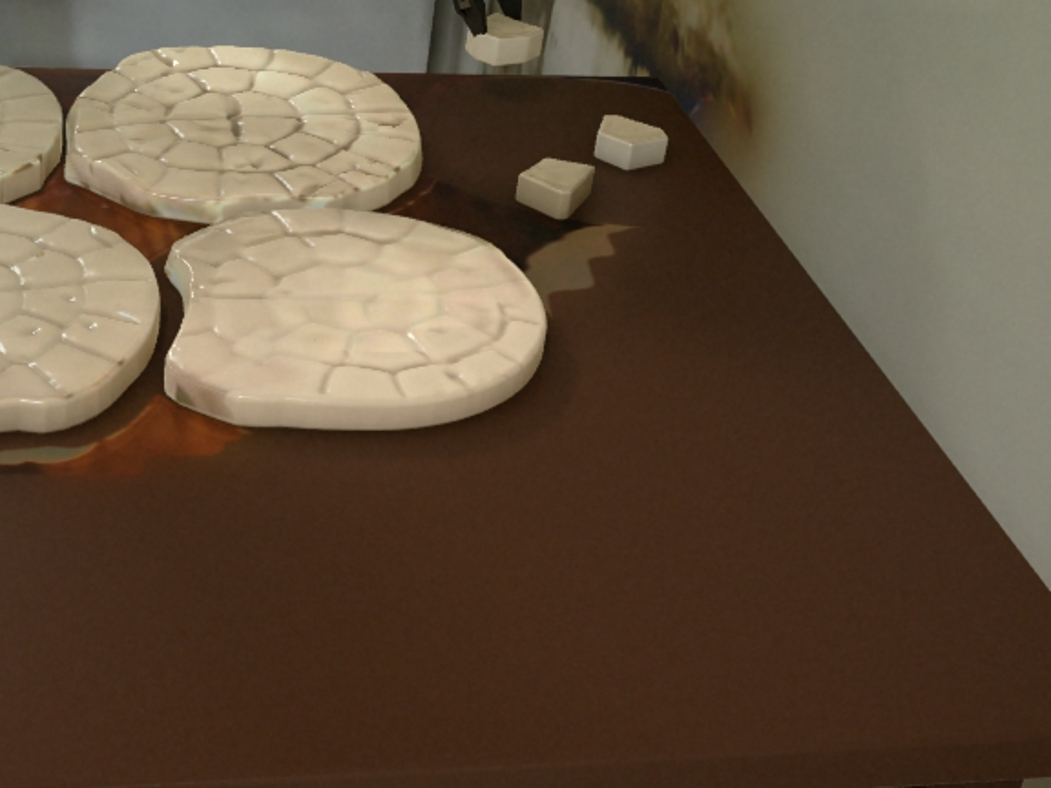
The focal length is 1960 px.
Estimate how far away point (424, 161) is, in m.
1.514
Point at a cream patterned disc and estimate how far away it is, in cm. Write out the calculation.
Position in the image: (334, 126)
Opposite edges: (65, 134), (419, 134)
Size in pixels = 419 - 65 = 354 px
Actual size ~ 26.8 cm
Depth = focal length * actual size / size in pixels = 1960 * 26.8 / 354 = 148.4 cm
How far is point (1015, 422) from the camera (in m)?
1.210
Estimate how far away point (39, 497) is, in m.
1.092
